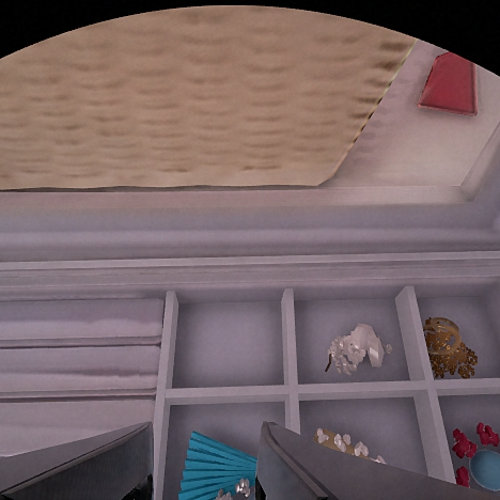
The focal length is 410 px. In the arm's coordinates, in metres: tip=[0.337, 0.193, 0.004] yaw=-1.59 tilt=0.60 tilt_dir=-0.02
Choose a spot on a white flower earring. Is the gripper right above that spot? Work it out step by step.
White flower earring: pixel (362, 334)
Going straight down, the gripper lands at: (215, 466)
Error right in the picture ≈ 0.064 m
Error up in the picture ≈ 0.051 m
Picture right, in the arm's axes = (cos(yaw), sin(yaw)) = (cos(-1.59), sin(-1.59)) = (-0.019, -1.000)
Picture up, in the arm's axes = (-sin(yaw), cos(yaw)) = (1.000, -0.019)
Move = error right × picture right + error up × picture up = 0.064 × (-0.019, -1.000) + 0.051 × (1.000, -0.019) = (0.050, -0.065) m
Goal = tip + move = (0.337, 0.193) + (0.050, -0.065) = (0.387, 0.128) m
Distance to move = √(0.050² + (-0.065)²) = 0.082 m
Lined up (within 0.02 m)? 0.082 ≥ 0.02, so no
